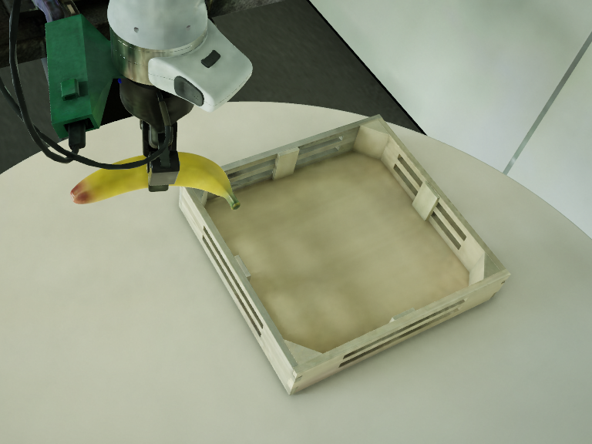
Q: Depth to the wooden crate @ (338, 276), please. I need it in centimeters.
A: Roughly 89.9 cm from the viewpoint.
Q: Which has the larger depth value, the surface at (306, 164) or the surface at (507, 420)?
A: The surface at (306, 164) is more distant.
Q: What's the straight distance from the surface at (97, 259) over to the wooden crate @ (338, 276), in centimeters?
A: Approximately 29.1 cm.
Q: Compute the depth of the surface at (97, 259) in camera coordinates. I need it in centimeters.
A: It's 85.7 cm away.
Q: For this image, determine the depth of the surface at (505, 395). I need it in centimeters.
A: Roughly 85.0 cm.
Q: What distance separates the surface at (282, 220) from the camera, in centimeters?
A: It's 93.4 cm away.
